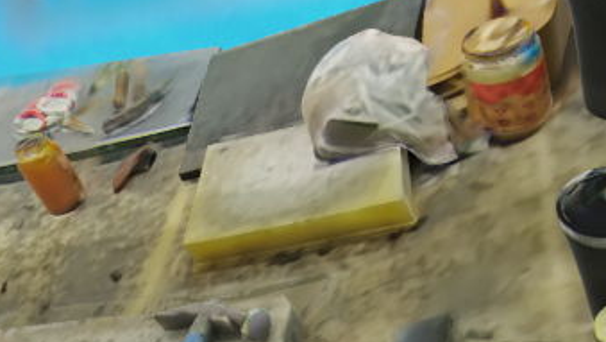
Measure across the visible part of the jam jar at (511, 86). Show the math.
Physical span ≈ 9.2 cm
Endpoints: (475, 97), (548, 76)
Span in the image = √((548 - 475)² + (97 - 76)²) = 76 px
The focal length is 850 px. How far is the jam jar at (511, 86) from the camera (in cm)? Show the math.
Depth = focal length × physical span / span in the image = 850 × 9.2 / 76 = 102.9 cm
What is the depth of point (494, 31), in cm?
106.3
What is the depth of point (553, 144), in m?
1.034
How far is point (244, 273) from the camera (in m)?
1.053
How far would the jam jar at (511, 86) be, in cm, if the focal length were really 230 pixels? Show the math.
Depth = focal length × physical span / span in the image = 230 × 9.2 / 76 = 27.8 cm
